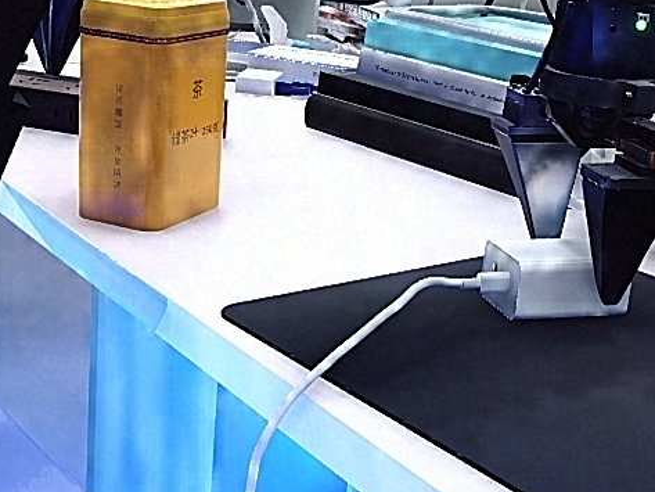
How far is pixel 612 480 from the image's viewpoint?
44.6 cm

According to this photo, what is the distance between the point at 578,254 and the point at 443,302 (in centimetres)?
7.4

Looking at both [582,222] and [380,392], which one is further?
[582,222]

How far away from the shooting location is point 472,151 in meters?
0.88

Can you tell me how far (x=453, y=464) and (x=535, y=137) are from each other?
0.24m

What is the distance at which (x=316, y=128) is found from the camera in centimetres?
101.1

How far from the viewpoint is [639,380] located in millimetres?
540

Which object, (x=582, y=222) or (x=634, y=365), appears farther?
(x=582, y=222)

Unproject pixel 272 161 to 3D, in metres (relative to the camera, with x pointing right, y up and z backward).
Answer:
(-0.041, 0.064, -0.897)

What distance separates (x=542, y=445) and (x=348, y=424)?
7.8cm

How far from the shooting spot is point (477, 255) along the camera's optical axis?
2.333ft

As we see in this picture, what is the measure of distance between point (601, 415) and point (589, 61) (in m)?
0.17

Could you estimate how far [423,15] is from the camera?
0.99 metres

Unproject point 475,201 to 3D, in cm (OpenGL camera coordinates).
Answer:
(10.4, 3.1, -83.1)

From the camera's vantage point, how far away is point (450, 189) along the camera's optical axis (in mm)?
859

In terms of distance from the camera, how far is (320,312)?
593mm

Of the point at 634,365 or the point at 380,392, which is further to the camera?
the point at 634,365
